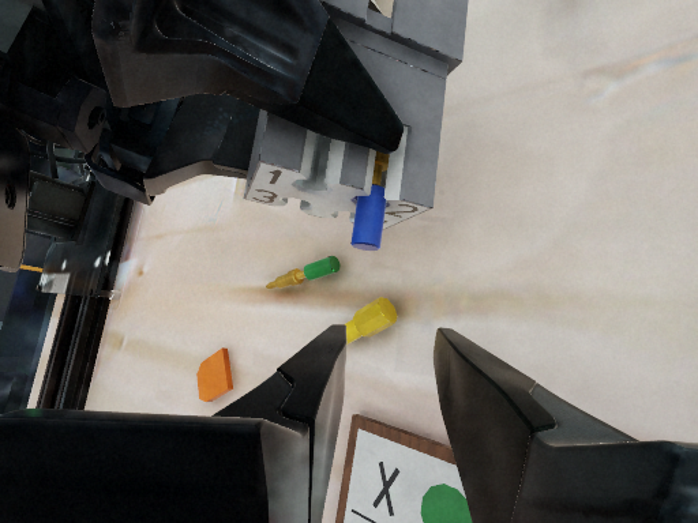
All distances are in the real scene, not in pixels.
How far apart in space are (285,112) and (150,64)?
34mm

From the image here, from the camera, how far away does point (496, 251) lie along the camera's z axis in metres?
0.168

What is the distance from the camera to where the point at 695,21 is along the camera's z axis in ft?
0.465

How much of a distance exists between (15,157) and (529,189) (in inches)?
7.01

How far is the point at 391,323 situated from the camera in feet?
0.604

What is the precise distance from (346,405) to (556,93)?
0.170m

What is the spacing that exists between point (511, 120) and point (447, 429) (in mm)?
141

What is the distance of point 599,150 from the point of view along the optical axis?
0.152m

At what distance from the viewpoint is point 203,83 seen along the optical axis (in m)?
0.096

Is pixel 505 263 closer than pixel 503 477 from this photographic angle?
No

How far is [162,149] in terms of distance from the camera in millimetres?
144

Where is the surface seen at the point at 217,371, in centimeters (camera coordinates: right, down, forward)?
(-8.7, 7.2, 26.2)

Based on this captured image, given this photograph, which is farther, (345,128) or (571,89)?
(571,89)

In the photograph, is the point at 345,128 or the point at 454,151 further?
the point at 454,151

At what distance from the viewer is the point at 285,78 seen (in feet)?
0.323

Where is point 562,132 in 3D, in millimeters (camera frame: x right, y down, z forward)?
(87, -53, 162)

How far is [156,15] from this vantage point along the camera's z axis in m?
0.079
